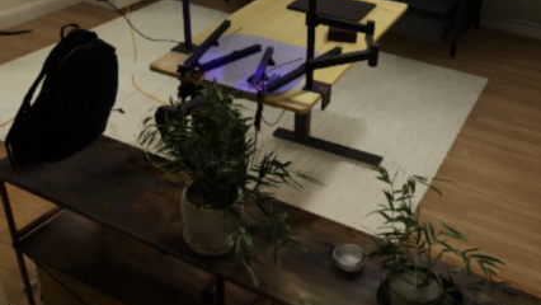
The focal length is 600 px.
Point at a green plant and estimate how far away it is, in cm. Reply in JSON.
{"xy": [212, 224], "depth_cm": 156.6}
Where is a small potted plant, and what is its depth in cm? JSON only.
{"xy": [405, 285], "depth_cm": 147.0}
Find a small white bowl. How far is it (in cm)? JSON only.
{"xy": [352, 262], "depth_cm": 165.0}
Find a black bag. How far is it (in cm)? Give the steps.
Position in the image: (45, 132)
Opposite edges: (43, 162), (107, 43)
Apparent span = √((107 - 43)² + (162 - 43)²) = 135 px
Real span ≈ 44.6 cm
Distance = focal length × real span / apparent span = 600 × 44.6 / 135 = 198.2 cm
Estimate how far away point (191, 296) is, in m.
1.928
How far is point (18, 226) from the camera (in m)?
2.814
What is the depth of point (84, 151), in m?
2.040
